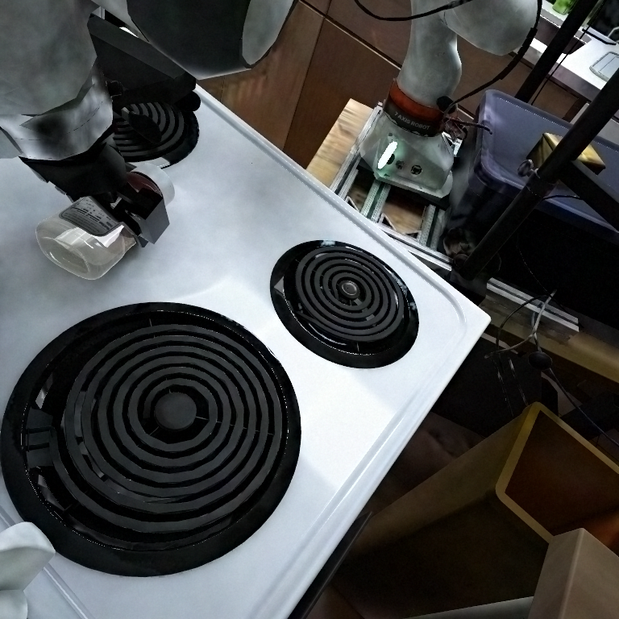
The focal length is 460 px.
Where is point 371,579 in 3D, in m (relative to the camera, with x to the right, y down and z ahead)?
(0.133, 0.582, 0.995)

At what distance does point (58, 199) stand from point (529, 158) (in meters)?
0.781

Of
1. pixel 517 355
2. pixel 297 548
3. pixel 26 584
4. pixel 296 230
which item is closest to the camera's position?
pixel 26 584

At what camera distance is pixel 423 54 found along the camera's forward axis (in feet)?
2.690

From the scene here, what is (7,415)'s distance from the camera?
1.206 ft

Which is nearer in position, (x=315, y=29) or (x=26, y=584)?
(x=26, y=584)

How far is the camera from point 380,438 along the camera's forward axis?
46.3 cm

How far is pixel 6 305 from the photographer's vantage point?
425mm

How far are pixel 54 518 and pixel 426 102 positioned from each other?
85.9 centimetres

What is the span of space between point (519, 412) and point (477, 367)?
0.182 meters

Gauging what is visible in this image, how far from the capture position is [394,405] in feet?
1.619

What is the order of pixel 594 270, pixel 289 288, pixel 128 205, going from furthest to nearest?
pixel 594 270 > pixel 289 288 > pixel 128 205

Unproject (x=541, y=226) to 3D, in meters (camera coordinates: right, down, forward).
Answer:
(0.417, -0.150, 0.830)

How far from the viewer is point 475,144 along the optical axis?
0.901 metres

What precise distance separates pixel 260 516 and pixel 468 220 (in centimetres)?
68.4

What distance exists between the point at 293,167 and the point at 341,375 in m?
0.341

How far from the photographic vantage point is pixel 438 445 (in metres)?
1.515

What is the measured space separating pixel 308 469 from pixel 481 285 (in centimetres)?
58.1

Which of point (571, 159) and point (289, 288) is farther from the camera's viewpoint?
point (571, 159)

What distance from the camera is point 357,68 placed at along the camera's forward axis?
1671 millimetres

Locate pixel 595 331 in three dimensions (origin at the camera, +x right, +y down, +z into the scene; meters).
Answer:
(0.584, 0.045, 0.941)

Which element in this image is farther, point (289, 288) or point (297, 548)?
point (289, 288)

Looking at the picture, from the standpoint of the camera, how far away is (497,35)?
28.35 inches
